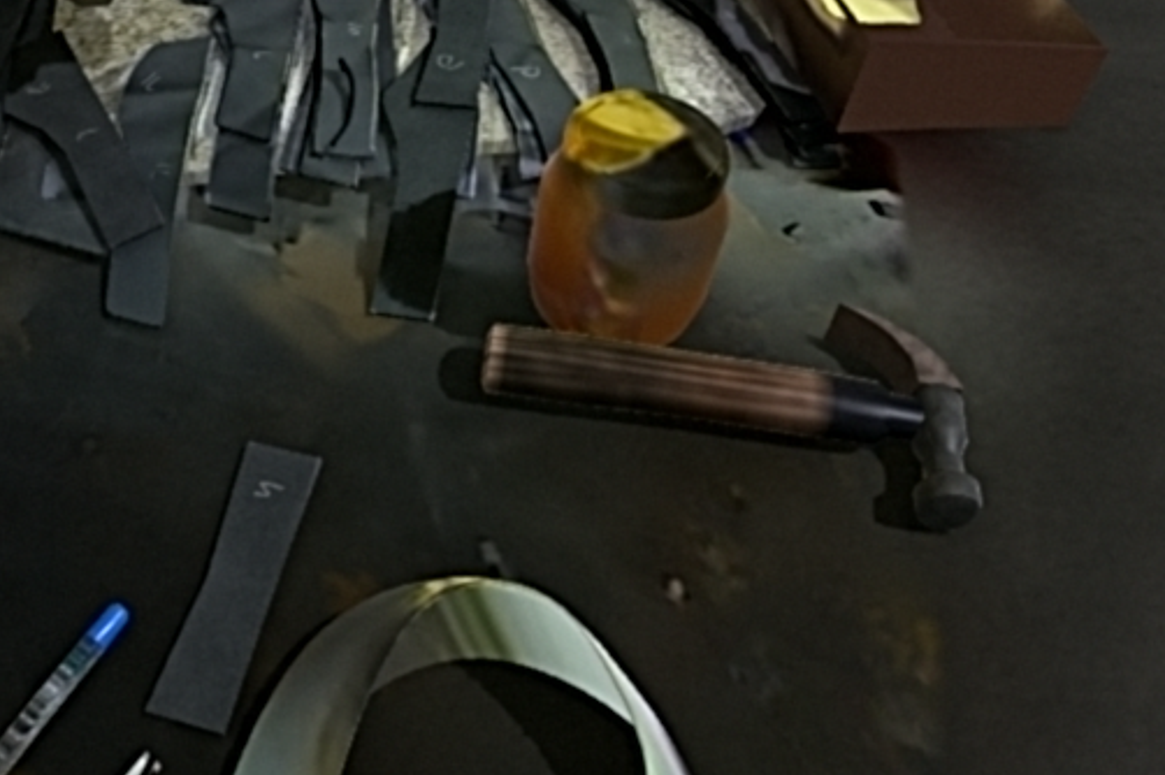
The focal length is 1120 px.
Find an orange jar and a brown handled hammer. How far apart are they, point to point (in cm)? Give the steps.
Orange jar: at (595, 251), depth ≈ 40.3 cm
Brown handled hammer: at (567, 374), depth ≈ 42.2 cm
Offset in the image plane ≈ 4.5 cm
Depth offset = 42.2 − 40.3 = 1.9 cm
Total distance = √(offset in the image plane² + depth offset²) = √(4.5² + 1.9²) = 4.9 cm
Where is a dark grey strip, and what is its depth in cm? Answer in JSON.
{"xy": [233, 613], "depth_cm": 36.8}
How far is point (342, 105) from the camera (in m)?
0.484
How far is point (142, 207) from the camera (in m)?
0.443
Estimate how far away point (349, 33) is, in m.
0.513
